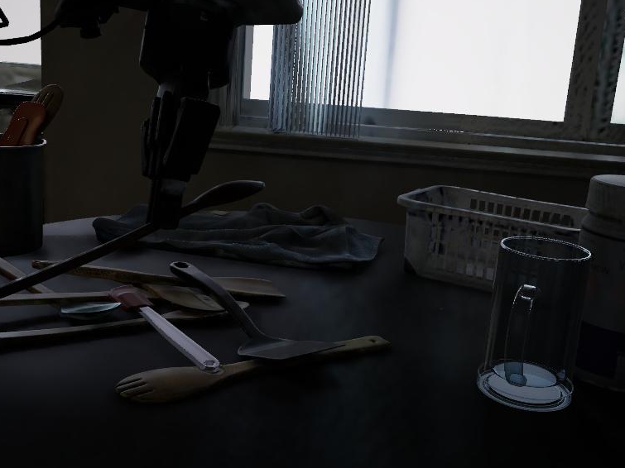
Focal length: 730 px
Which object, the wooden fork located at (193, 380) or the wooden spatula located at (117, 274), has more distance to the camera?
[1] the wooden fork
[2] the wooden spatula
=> 2
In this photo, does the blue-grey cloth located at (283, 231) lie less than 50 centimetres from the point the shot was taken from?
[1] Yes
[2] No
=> 2
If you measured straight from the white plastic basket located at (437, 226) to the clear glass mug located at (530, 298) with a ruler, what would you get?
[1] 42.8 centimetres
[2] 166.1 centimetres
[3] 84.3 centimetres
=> 1
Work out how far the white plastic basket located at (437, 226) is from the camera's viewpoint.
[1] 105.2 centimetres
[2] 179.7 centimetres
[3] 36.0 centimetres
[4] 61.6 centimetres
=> 1
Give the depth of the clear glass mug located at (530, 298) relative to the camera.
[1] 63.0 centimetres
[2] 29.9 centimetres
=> 1
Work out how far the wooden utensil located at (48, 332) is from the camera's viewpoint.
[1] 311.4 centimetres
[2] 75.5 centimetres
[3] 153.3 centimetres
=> 2
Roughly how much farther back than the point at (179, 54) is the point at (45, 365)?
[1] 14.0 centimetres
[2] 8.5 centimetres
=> 1
